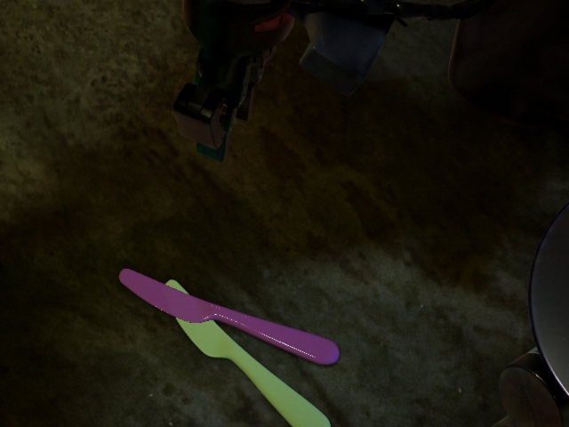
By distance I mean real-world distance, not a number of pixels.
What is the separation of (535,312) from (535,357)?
25 mm

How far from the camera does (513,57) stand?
122.4cm

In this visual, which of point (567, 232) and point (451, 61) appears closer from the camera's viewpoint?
point (567, 232)

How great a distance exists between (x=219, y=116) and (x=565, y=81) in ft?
1.002

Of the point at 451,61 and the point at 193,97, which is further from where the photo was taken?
the point at 451,61

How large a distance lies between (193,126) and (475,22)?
1.134 ft

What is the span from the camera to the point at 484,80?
1245mm

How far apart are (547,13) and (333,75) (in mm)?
310

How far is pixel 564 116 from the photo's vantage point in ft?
4.029

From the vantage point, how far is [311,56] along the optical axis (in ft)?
3.112

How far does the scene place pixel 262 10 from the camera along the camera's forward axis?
981 mm

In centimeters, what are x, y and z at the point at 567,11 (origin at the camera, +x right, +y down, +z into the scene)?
(21.0, -15.0, 117.7)

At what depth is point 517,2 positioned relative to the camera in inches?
49.86

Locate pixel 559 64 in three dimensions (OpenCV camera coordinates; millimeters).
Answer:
(207, -112, 1194)

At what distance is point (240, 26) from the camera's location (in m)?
0.990

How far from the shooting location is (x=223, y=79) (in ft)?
3.366

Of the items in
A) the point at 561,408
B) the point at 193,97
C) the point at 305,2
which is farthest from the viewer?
the point at 193,97
